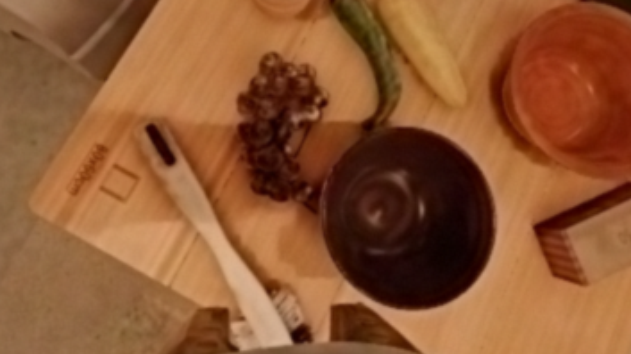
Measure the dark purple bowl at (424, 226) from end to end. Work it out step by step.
Actual span ≈ 14.3 cm
Edges: (347, 280), (470, 157)
Span in pixels = √((470 − 347)² + (280 − 157)²) = 174 px
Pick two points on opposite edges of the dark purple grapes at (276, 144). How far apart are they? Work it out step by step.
Actual span ≈ 13.1 cm
Edges: (271, 198), (286, 62)
Span in pixels = √((286 − 271)² + (198 − 62)²) = 137 px
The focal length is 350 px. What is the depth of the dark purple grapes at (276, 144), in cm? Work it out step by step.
Distance from the camera = focal length × actual span / span in pixels = 350 × 13.1 / 137 = 33.5 cm
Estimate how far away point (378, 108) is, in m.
0.354
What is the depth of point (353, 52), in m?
0.370
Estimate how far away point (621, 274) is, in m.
0.354
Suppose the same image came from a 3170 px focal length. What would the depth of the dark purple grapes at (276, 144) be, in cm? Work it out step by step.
Distance from the camera = focal length × actual span / span in pixels = 3170 × 13.1 / 137 = 303.1 cm
